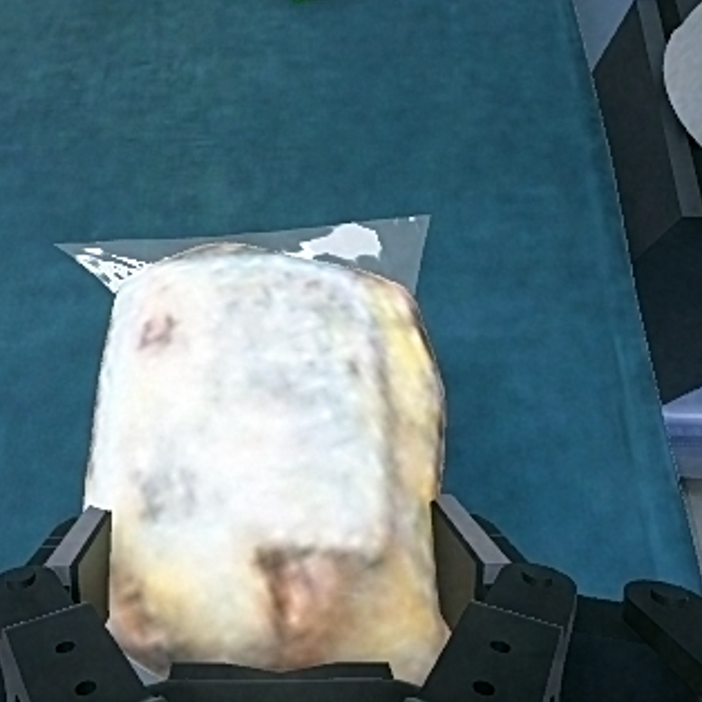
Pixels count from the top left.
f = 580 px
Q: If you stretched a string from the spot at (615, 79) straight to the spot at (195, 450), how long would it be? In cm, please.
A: 34.0
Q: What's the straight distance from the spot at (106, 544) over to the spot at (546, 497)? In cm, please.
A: 16.8
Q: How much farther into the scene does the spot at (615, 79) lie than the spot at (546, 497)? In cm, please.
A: 12.6
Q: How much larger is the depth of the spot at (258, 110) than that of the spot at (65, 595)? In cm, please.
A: 20.1
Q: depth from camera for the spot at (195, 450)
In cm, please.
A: 12.9
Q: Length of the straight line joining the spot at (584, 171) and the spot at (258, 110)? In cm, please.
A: 15.9
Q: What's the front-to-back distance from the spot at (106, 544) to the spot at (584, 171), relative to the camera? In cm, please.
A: 17.4
